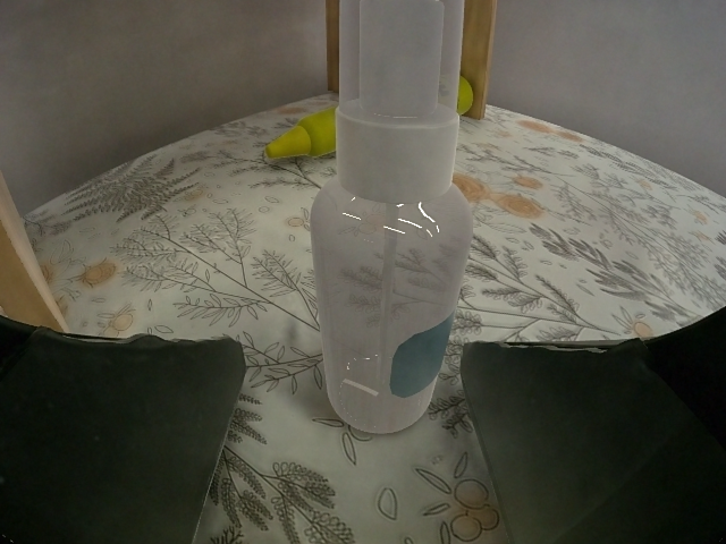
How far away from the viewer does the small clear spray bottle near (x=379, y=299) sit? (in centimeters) 6.4 centimeters
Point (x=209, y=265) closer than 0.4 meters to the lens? Yes
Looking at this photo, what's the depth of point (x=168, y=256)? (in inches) 6.5 inches
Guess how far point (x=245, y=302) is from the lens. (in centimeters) 14.3 centimeters
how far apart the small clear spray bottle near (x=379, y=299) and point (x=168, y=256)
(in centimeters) 14.1 centimeters
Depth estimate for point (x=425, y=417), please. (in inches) 4.1 inches
